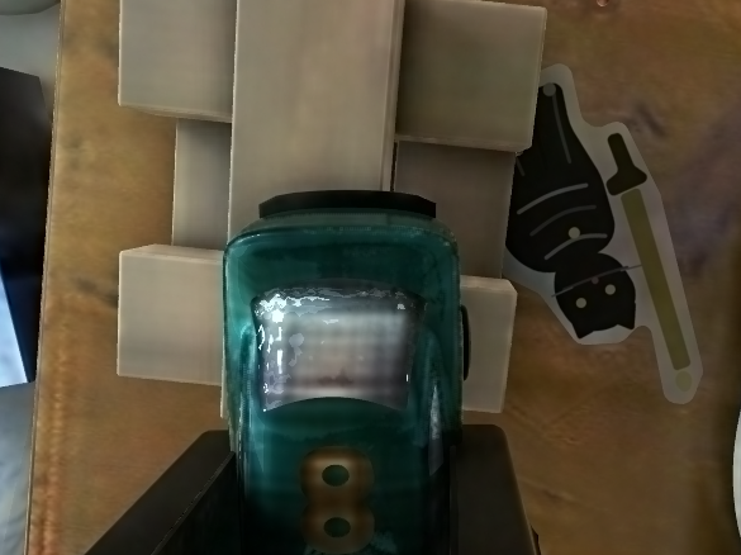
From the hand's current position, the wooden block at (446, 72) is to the right.
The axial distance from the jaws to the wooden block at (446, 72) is 4cm.
